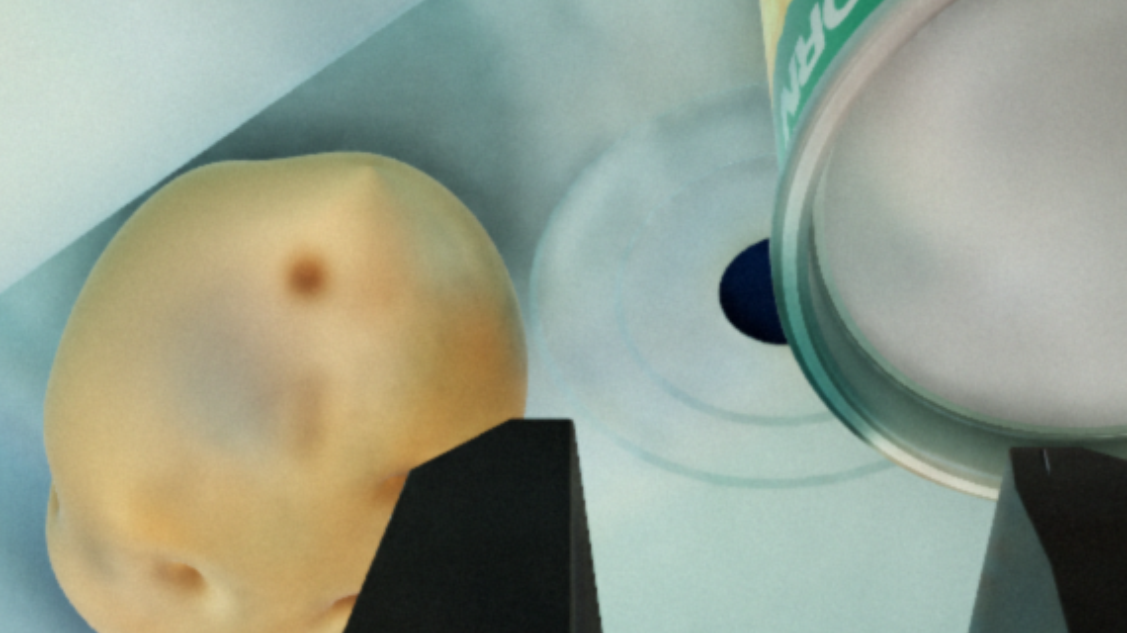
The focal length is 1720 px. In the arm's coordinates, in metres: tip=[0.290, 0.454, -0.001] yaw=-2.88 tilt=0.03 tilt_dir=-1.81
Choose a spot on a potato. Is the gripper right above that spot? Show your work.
Potato: pixel (301, 386)
Spot straight below the gripper: (738, 2)
Offset right in the picture ≈ -0.047 m
Offset up in the picture ≈ -0.025 m
Picture right, in the arm's axes = (cos(yaw), sin(yaw)) = (cos(-2.88), sin(-2.88)) = (-0.966, -0.259)
Picture up, in the arm's axes = (-sin(yaw), cos(yaw)) = (0.259, -0.966)
Move = offset right × picture right + offset up × picture up = -0.047 × (-0.966, -0.259) + (-0.025) × (0.259, -0.966) = (0.039, 0.036) m
New position = tip + move = (0.290, 0.454) + (0.039, 0.036) = (0.329, 0.490) m
Distance to move = √(0.039² + 0.036²) = 0.053 m
Lined up (within 0.02 m)? 0.053 ≥ 0.02, so no
